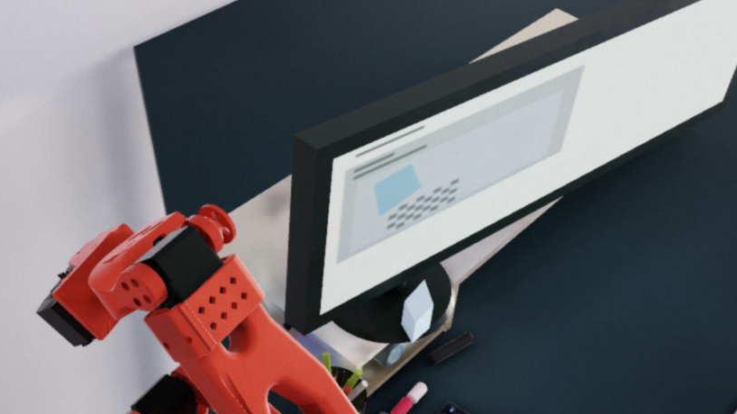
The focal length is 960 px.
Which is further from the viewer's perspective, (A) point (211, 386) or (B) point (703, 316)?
(B) point (703, 316)

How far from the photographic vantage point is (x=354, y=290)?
30.42 inches

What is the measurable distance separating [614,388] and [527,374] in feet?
0.270

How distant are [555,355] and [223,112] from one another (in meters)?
0.496

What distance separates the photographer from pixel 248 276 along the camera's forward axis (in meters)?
0.504

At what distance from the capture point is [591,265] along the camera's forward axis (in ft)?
3.314

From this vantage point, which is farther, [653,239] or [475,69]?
[653,239]

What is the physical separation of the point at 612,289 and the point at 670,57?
0.814 ft

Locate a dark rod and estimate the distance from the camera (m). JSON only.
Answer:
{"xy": [445, 353], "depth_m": 0.897}

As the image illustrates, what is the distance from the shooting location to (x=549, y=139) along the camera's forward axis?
83.0cm

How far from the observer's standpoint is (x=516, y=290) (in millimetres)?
976

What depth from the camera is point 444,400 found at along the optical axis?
870 mm

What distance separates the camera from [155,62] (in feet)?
4.011

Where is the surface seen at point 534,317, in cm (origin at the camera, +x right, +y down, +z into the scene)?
(16.5, 10.9, 95.1)

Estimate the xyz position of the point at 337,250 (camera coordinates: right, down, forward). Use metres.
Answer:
(-0.023, 0.033, 0.725)

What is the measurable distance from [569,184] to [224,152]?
1.335ft

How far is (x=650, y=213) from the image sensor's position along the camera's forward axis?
1.077 meters
